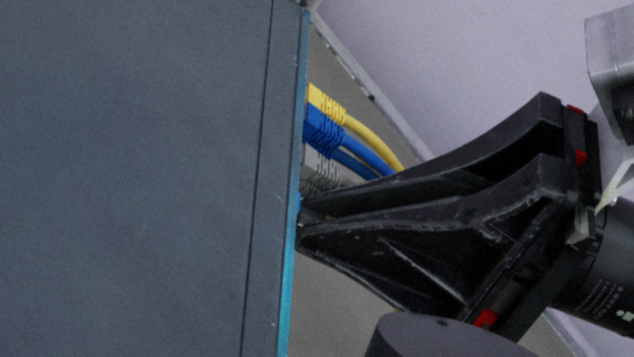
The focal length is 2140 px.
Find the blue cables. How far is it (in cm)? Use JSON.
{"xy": [353, 144], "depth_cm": 97.8}
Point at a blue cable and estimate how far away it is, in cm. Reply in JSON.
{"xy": [356, 168], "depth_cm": 98.7}
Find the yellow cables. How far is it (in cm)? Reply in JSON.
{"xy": [380, 148], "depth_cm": 100.1}
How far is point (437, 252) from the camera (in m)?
0.931
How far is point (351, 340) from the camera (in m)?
1.305
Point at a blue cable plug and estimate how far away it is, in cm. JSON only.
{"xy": [332, 138], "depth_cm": 97.3}
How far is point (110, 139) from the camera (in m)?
0.863
